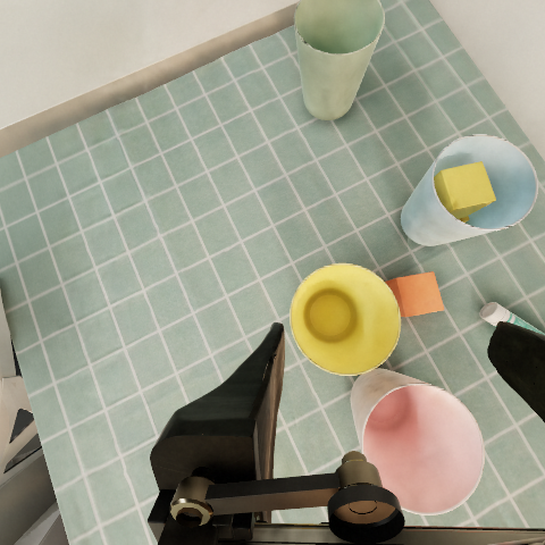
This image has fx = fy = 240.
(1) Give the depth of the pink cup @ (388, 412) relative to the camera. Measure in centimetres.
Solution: 22.5
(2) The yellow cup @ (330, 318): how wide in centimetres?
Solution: 7.7
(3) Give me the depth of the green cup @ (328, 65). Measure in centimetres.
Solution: 20.4
